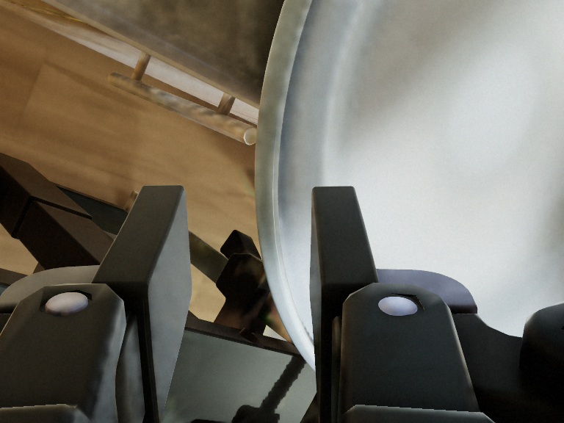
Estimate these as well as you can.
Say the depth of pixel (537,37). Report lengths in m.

In this image, the depth of pixel (537,37) is roughly 0.244 meters.

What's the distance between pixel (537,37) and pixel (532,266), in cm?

The real-world distance between pixel (537,37) and pixel (532,266) is approximately 9.6 centimeters.

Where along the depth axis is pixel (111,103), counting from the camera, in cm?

Relative to the camera, pixel (111,103) sits at a depth of 112.4 centimeters.

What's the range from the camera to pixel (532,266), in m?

The range from the camera to pixel (532,266) is 0.284 meters.

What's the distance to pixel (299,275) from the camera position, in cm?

Along the camera's viewing axis, pixel (299,275) is 18.8 centimeters out.

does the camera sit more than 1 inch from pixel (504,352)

yes

